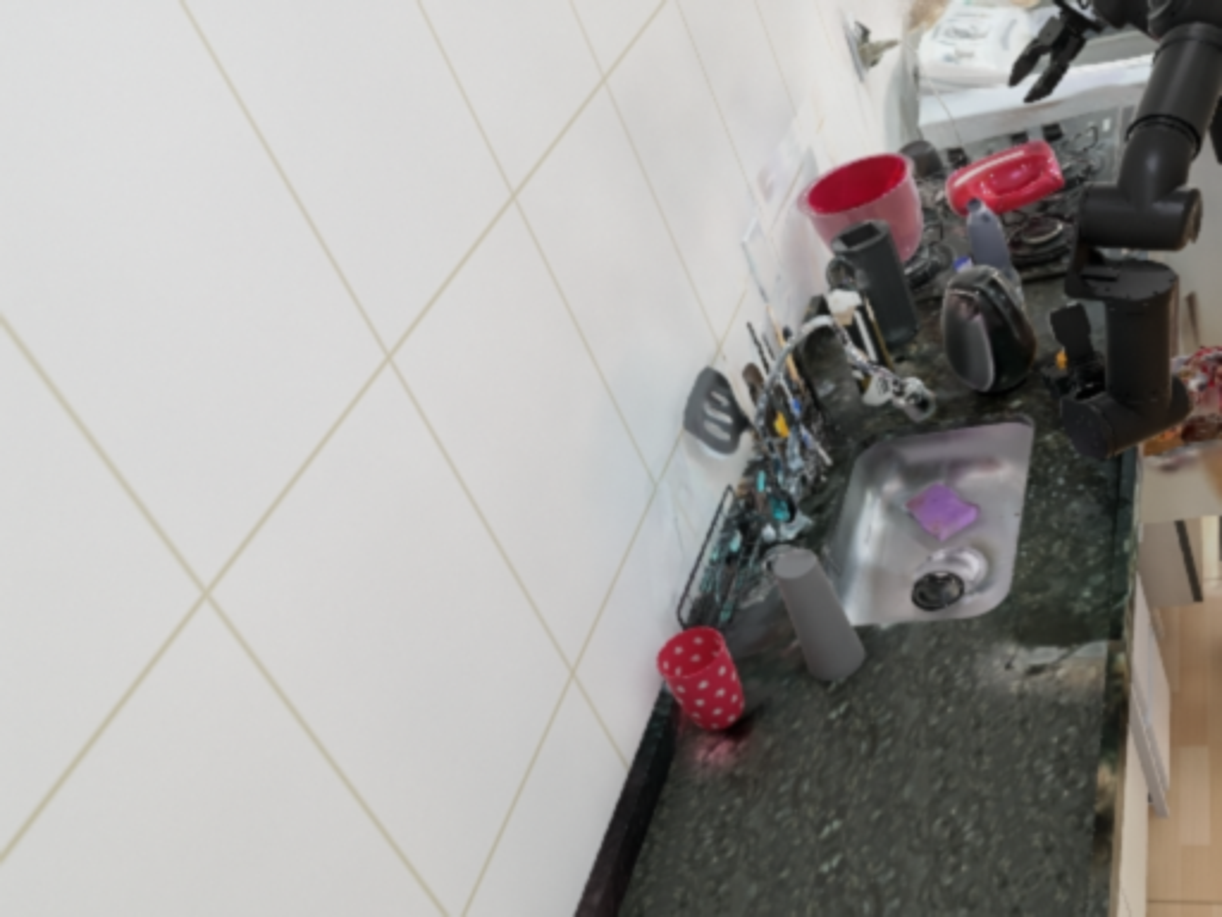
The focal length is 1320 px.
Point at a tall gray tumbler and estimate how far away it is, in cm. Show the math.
Location: (836, 634)
Edge pixels: (784, 554), (844, 675)
Size in pixels = √((844 - 784)² + (675 - 554)²) = 135 px
Physical size ≈ 18.0 cm
Depth = focal length × physical size / size in pixels = 1320 × 18.0 / 135 = 176.0 cm
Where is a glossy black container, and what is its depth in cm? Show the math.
Location: (994, 366)
Edge pixels: (990, 267), (990, 395)
Size in pixels = 395 - 267 = 128 px
Physical size ≈ 20.2 cm
Depth = focal length × physical size / size in pixels = 1320 × 20.2 / 128 = 208.3 cm
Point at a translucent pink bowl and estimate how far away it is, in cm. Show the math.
Location: (905, 194)
Edge pixels: (797, 207), (920, 207)
Size in pixels = 920 - 797 = 123 px
Physical size ≈ 22.0 cm
Depth = focal length × physical size / size in pixels = 1320 × 22.0 / 123 = 236.1 cm
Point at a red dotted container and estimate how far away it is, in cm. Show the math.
Location: (710, 684)
Edge pixels: (679, 633), (726, 725)
Size in pixels = √((726 - 679)² + (725 - 633)²) = 103 px
Physical size ≈ 13.2 cm
Depth = focal length × physical size / size in pixels = 1320 × 13.2 / 103 = 169.2 cm
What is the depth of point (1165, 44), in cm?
159.2
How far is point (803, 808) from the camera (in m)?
1.547
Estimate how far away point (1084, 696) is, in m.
1.512
